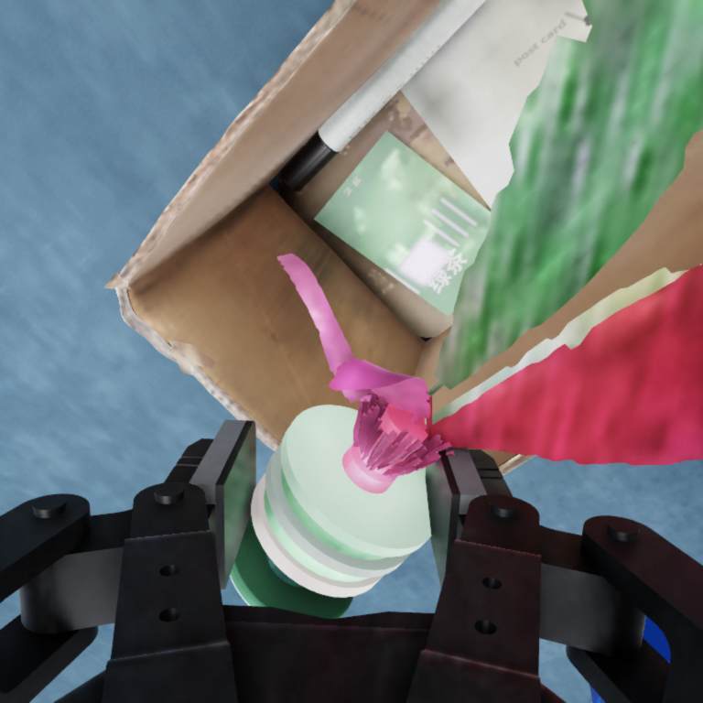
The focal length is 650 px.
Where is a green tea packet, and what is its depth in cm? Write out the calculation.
Position in the image: (423, 247)
Edge pixels: (381, 268), (450, 180)
Apparent span = √((450 − 381)² + (268 − 180)²) = 112 px
Real span ≈ 6.0 cm
Depth = focal length × real span ÷ apparent span = 650 × 6.0 ÷ 112 = 34.8 cm
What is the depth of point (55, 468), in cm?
49.3
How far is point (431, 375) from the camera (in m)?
0.326
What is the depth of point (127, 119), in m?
0.352
